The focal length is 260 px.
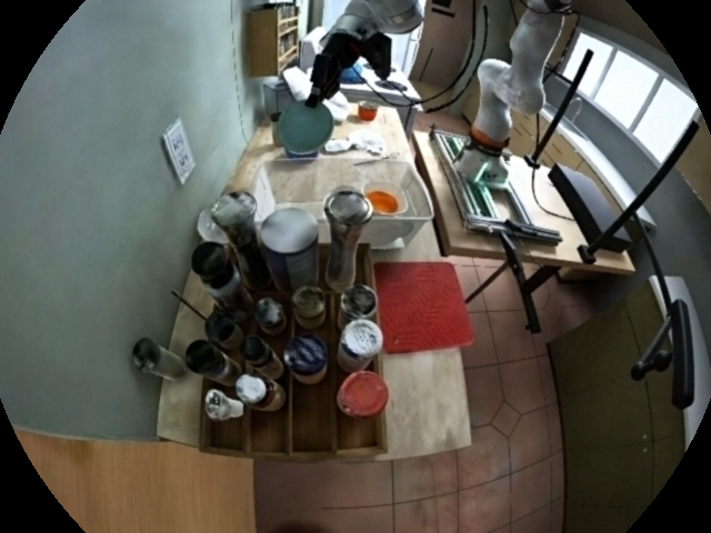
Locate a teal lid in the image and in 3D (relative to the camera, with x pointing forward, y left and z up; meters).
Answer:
(306, 129), at (0.441, 0.093, 0.259)

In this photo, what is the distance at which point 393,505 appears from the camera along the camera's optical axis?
0.879 meters

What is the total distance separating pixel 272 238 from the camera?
1.168ft

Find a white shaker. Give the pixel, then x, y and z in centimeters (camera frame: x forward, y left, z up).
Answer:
(351,364), at (34.8, 0.5, -13.8)

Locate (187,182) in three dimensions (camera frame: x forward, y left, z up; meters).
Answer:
(0.426, 0.334, 0.166)

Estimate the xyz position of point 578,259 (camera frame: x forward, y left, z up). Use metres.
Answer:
(0.709, -0.811, 0.026)

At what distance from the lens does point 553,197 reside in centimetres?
89.9

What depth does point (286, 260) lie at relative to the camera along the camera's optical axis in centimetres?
36.1

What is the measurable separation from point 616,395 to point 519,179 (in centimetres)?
128.6

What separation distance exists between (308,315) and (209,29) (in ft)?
2.061

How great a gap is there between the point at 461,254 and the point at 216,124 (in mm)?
723

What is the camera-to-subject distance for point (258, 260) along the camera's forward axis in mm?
407

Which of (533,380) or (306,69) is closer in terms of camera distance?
(306,69)

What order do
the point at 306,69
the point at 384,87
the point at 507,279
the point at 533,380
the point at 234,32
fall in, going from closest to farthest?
the point at 234,32 < the point at 306,69 < the point at 384,87 < the point at 533,380 < the point at 507,279

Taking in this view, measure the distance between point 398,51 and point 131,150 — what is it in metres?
2.153

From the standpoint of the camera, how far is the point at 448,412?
15.07 inches

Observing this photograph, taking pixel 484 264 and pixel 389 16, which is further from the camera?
pixel 484 264

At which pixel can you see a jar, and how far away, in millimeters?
(253, 351), 261 millimeters

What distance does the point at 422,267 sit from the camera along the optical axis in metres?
0.537

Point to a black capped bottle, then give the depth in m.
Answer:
(240, 303), 0.370 m

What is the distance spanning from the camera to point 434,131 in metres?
0.916
